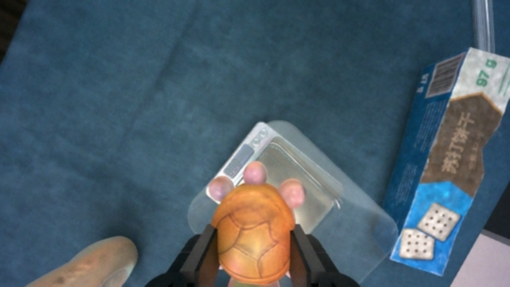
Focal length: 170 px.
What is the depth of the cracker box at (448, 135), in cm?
15.2
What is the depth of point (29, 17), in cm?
19.7
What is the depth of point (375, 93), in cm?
20.3
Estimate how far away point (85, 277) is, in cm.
14.4
